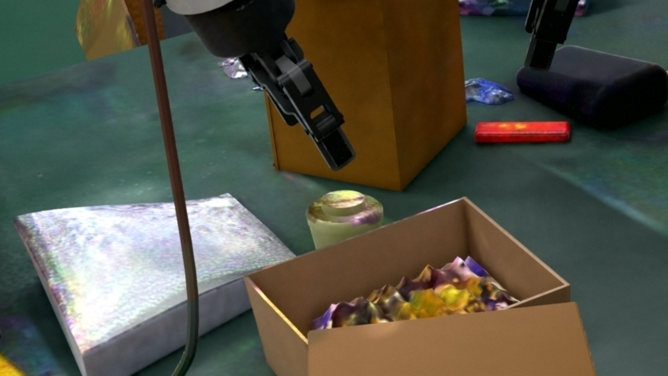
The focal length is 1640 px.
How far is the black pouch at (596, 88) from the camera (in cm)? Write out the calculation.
True size ≈ 14.0 cm
Opposite edges: (517, 71), (665, 103)
Size in pixels = √((665 − 517)² + (103 − 71)²) = 151 px
Distance from the camera = focal length × true size / size in pixels = 1640 × 14.0 / 151 = 152.1 cm
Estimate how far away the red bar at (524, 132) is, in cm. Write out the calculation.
True size ≈ 8.2 cm
Opposite edges: (475, 132), (569, 132)
Size in pixels = 569 − 475 = 94 px
Distance from the camera = focal length × true size / size in pixels = 1640 × 8.2 / 94 = 143.1 cm
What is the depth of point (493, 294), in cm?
115.6
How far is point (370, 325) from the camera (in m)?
1.023
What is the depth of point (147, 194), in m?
1.424
